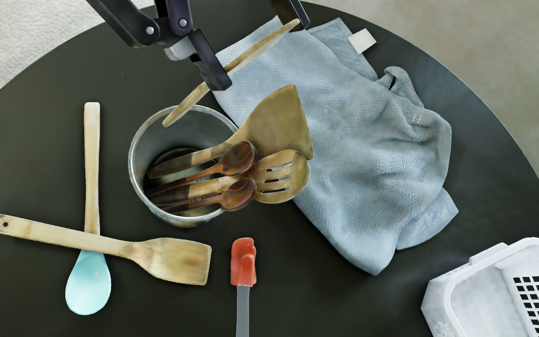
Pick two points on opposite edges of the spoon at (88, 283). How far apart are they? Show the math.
Physical span ≈ 8.6 cm
Opposite edges: (81, 314), (97, 252)
Span in the image = √((97 - 81)² + (314 - 252)²) = 64 px
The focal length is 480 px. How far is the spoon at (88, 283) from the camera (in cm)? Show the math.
Distance = focal length × physical span / span in the image = 480 × 8.6 / 64 = 64.5 cm
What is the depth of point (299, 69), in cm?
78.1
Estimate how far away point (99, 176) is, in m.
0.70
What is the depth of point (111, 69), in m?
0.74
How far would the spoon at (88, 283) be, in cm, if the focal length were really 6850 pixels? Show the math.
Distance = focal length × physical span / span in the image = 6850 × 8.6 / 64 = 920.5 cm
